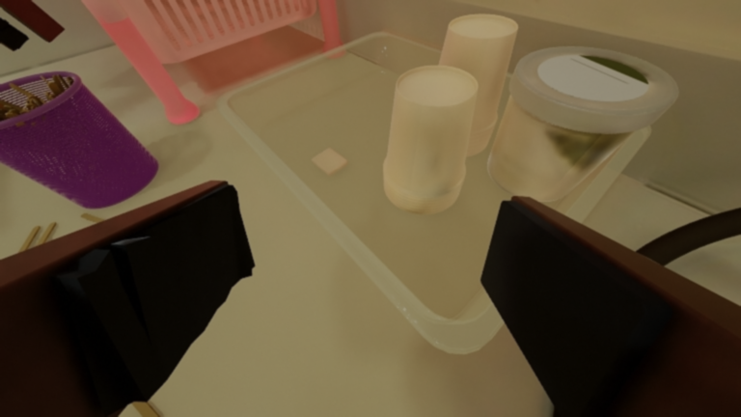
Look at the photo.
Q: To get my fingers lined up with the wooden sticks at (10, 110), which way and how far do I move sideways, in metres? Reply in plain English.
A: To be in line with the wooden sticks at (10, 110), the fingertips should slide 0.257 m left.
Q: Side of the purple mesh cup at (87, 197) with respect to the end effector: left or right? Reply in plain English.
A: To bring the tool in line with the purple mesh cup at (87, 197), nudge it left.
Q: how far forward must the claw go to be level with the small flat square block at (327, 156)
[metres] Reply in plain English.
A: Projected onto the approach axis, the distance from the fingertips to the small flat square block at (327, 156) comes to 0.200 m.
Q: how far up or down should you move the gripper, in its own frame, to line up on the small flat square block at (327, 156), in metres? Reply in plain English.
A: In the gripper frame, the vertical correction needed to align with the small flat square block at (327, 156) is 0.016 m down.
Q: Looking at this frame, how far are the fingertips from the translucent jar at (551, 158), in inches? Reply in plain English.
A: The translucent jar at (551, 158) lies roughly 6.8 in from the fingertips.
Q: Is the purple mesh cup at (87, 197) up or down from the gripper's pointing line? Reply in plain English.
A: For pointing at the purple mesh cup at (87, 197), the required vertical shift in the end effector's frame is down.
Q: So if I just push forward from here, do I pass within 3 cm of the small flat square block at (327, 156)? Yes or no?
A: No.
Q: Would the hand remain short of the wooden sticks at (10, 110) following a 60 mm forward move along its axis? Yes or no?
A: Yes.
